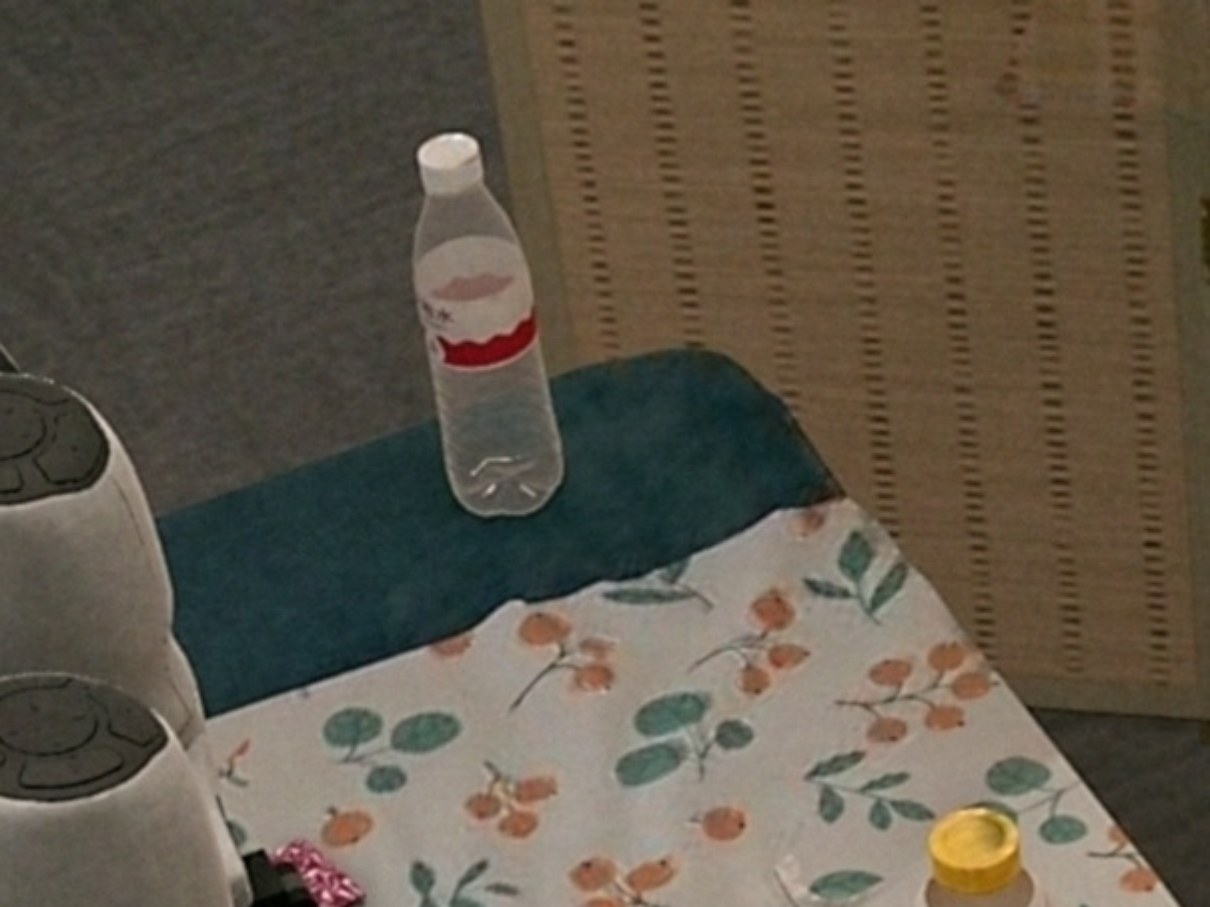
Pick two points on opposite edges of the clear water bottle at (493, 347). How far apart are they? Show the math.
True span ≈ 5.9 cm
Endpoints: (428, 359), (538, 340)
Apparent span = √((538 - 428)² + (359 - 340)²) = 112 px
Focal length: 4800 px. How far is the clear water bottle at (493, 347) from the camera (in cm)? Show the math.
Distance from the camera = focal length · true span / apparent span = 4800 · 5.9 / 112 = 252.9 cm
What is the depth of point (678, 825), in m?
2.38
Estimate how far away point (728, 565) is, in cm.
252.8
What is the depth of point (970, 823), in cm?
203.1
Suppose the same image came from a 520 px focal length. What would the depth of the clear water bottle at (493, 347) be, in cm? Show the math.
Distance from the camera = focal length · true span / apparent span = 520 · 5.9 / 112 = 27.4 cm
